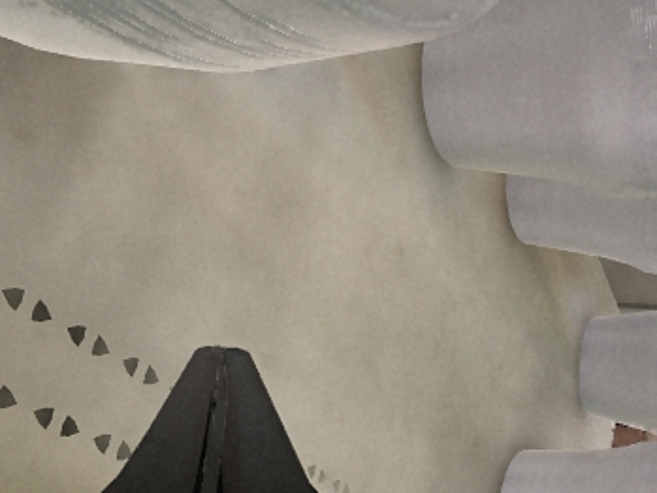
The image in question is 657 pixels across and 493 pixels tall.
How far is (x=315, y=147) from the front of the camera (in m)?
0.331

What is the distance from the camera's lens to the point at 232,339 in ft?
0.922

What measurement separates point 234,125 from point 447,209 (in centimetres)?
20.6

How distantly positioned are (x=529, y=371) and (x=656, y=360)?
0.516 feet

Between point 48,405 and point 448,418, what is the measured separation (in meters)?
0.307

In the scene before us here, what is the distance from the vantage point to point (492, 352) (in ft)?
1.745

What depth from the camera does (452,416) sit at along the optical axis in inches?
18.59

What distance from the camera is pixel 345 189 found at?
1.161 feet

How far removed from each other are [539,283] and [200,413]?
1.881ft

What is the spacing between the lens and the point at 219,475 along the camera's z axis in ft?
0.221

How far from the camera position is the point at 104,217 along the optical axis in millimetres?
226

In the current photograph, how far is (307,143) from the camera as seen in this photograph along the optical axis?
1.068 feet

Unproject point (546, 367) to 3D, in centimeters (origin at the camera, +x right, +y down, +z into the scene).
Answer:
(17.7, 10.1, 64.8)

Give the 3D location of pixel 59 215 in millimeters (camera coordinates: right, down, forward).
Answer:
(-77, -9, 211)

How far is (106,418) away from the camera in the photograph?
226 mm

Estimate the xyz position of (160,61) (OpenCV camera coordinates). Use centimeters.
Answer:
(-2.2, -2.4, 9.7)
